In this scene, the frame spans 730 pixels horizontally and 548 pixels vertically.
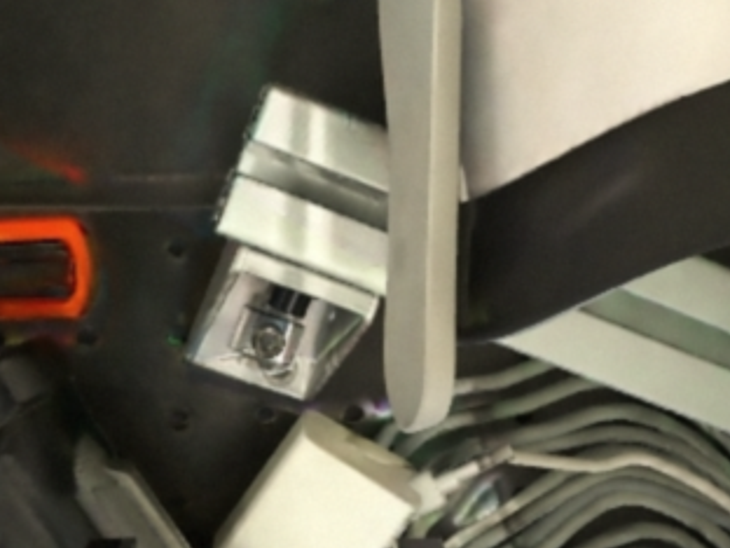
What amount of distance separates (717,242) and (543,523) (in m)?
0.17

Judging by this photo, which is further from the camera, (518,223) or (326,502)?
(326,502)

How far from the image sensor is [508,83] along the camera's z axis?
7.70 inches

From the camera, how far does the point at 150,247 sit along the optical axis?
12.94 inches

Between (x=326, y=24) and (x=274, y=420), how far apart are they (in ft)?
0.38

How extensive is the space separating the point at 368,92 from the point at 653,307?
0.10 m

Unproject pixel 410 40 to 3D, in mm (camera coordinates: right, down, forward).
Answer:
(9, -44, 221)

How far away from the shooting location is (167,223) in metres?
0.33

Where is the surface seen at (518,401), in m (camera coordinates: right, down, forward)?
(0.043, 0.036, 0.339)

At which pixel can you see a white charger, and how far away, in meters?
[342, 481], 0.312 meters

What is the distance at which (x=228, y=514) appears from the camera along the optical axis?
0.34 metres

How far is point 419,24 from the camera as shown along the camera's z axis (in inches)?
8.53

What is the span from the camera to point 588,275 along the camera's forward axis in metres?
0.19

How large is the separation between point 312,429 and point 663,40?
165mm

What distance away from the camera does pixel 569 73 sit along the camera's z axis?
0.19m

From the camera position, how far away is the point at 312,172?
0.998 feet
